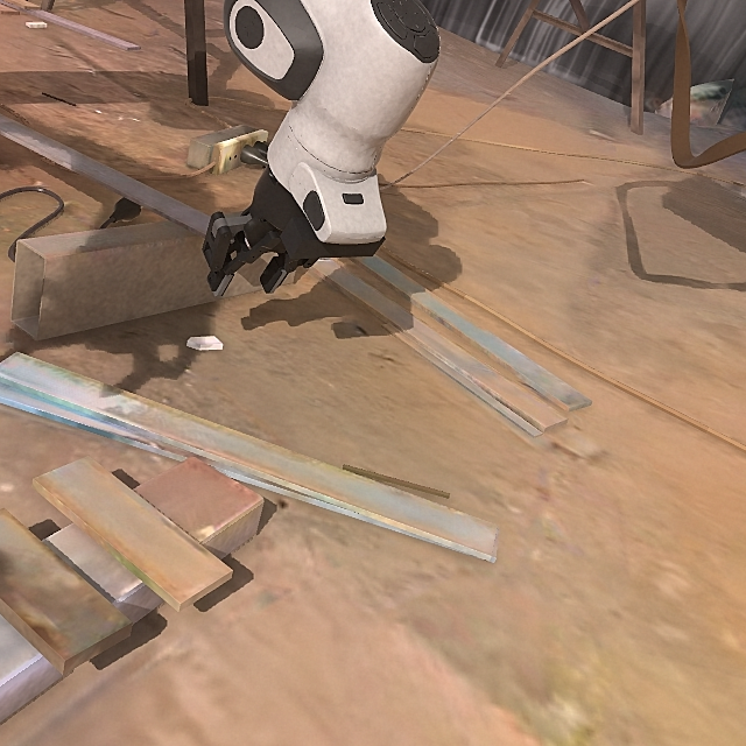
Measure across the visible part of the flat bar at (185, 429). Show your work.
True span ≈ 48.1 cm
Opposite edges: (0, 362), (494, 543)
Span in pixels = √((494 - 0)² + (543 - 362)²) = 526 px
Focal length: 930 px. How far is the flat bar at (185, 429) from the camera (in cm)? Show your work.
Depth = focal length · true span / span in pixels = 930 · 48.1 / 526 = 85.0 cm
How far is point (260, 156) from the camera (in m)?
1.582
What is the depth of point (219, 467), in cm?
81.9
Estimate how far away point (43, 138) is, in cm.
124.4
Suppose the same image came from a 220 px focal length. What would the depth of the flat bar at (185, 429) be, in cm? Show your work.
Depth = focal length · true span / span in pixels = 220 · 48.1 / 526 = 20.1 cm
